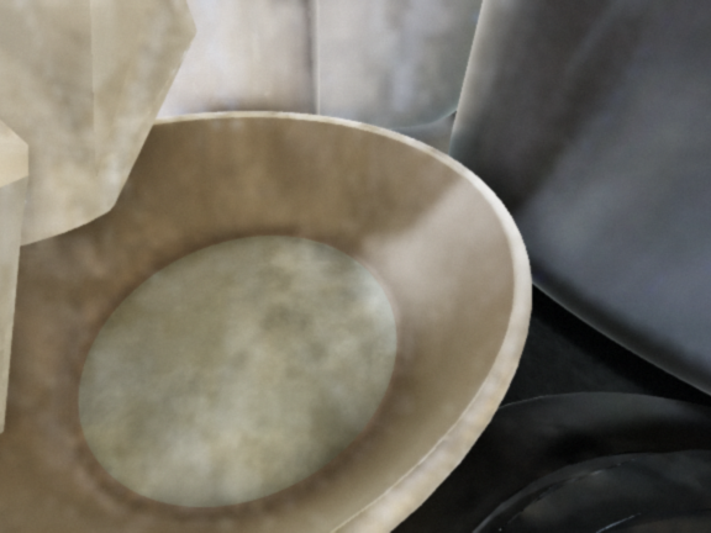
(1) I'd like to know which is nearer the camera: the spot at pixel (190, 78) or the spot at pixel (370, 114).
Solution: spot at pixel (190, 78)
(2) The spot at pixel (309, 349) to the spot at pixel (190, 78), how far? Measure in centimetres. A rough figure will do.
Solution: 9
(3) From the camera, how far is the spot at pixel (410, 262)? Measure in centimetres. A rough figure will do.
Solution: 9
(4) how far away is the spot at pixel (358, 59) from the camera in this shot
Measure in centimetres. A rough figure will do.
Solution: 17
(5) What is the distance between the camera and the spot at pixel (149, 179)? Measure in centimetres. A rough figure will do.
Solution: 9
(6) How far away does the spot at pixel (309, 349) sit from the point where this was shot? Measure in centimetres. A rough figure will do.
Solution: 8
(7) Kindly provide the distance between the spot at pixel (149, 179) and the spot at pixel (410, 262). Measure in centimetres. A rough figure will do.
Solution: 9
